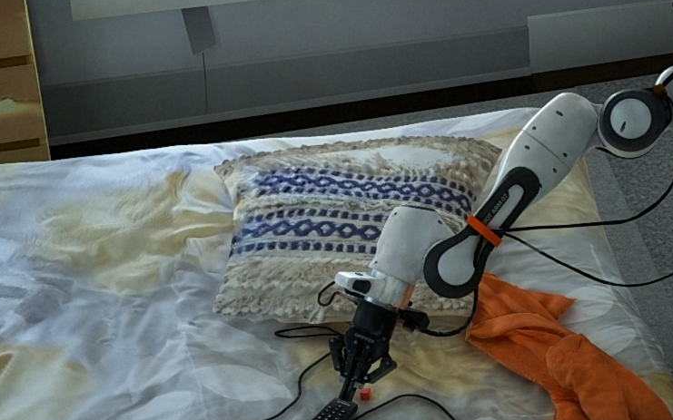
Q1. Tell me the distance from the viewpoint to the black remote control near column 332, row 415. I need it in metres.
A1. Roughly 4.59 metres.

Q2. how much farther is pixel column 501, row 126 compared to pixel column 509, row 200
I need it in metres.
A2. Roughly 0.99 metres.

Q3. What depth would a depth sensor at the camera report for pixel column 388, row 220, in metres?
A3. Roughly 4.47 metres.

Q4. How far away from the viewer does pixel column 583, row 211 sit, in metres?
A4. Roughly 5.15 metres.

Q5. is pixel column 651, row 137 closer than 10 metres to the camera
A5. Yes.

Q6. How far are pixel column 509, row 200 and pixel column 583, row 211 from each other, in metres?
A6. Roughly 0.78 metres.

Q7. Report the depth value at pixel column 569, row 319. I need it in metres.
A7. Roughly 4.81 metres.

Q8. Between the black remote control near column 332, row 415 and pixel column 388, row 220, how far is it, in metres?
A8. Roughly 0.38 metres.

